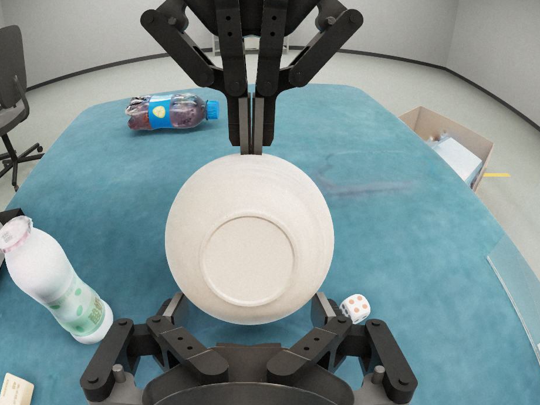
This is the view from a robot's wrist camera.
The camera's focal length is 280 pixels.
Q1. to reach the drink bottle at x=166, y=110 do the jaws go right?
(A) Yes
(B) No
A1. B

Q2. Moving forward 0.14 metres along where it's aimed, does the hand stay short of the drink bottle at x=166, y=110?
(A) Yes
(B) No
A2. A

